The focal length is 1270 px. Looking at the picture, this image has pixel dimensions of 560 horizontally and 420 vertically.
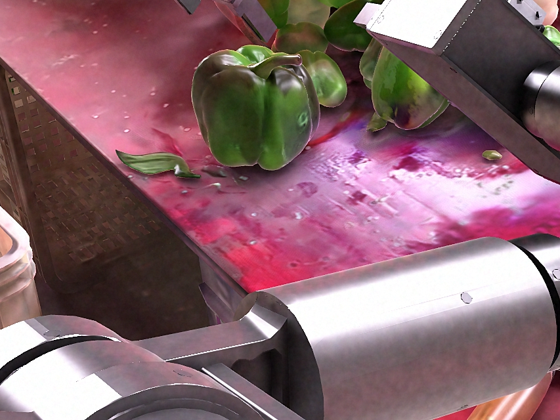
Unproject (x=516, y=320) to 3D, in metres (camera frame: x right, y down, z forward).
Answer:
(0.083, 0.039, 0.447)

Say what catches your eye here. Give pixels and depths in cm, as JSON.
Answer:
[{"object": "green bell pepper", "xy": [242, 100], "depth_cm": 104.1}, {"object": "green leaf", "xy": [166, 163], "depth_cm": 111.3}]

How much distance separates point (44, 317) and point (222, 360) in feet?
0.192

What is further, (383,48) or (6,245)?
(6,245)

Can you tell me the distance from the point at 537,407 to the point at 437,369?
1.263 feet

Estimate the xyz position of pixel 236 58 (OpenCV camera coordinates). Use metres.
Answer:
(-0.036, -0.127, 1.061)

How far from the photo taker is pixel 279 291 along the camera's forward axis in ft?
1.394

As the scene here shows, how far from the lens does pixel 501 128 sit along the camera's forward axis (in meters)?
0.709

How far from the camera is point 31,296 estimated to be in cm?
119.4

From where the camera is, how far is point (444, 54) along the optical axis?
0.637 m

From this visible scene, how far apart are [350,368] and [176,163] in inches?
28.19

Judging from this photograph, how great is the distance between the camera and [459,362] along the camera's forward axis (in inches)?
17.08

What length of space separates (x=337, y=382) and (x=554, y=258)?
0.112 m

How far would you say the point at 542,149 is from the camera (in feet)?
2.239

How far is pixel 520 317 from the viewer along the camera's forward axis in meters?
0.448

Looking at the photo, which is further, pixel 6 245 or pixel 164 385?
pixel 6 245

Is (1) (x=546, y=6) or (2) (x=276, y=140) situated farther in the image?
(1) (x=546, y=6)

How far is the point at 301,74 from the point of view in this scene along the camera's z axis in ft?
3.514
